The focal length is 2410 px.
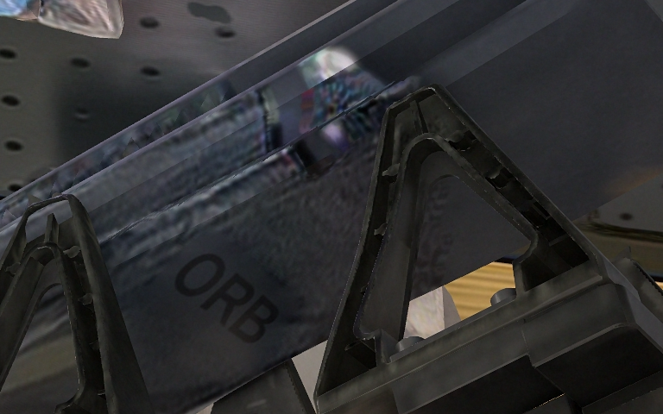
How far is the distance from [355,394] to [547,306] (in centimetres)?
4.1

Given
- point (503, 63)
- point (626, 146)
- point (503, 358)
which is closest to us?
point (503, 358)

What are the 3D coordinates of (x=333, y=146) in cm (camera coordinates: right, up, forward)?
(0.0, 1.3, 51.5)

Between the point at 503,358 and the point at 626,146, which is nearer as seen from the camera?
the point at 503,358

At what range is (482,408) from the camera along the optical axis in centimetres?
44.9

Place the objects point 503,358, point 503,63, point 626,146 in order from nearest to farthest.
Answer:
point 503,358 → point 503,63 → point 626,146

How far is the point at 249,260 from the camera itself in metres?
0.55

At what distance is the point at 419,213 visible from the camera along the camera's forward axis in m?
0.49

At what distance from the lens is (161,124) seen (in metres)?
0.54

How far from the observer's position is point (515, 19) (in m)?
0.50

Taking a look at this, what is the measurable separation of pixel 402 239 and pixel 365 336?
3.1cm

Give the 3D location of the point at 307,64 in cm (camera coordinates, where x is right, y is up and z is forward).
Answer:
(-0.5, 3.1, 51.5)

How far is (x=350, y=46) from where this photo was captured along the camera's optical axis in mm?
512

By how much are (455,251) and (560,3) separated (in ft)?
0.28

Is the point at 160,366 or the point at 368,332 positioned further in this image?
the point at 160,366

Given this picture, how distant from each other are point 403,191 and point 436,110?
0.070ft

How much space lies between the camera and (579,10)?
49.8 centimetres

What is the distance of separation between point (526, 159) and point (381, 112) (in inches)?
1.74

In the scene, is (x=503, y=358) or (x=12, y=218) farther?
(x=12, y=218)

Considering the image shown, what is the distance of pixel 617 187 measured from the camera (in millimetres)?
558

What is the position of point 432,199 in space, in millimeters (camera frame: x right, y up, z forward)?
(23, 2, 543)

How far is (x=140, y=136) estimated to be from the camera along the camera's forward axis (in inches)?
21.49

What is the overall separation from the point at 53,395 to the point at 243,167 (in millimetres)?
86
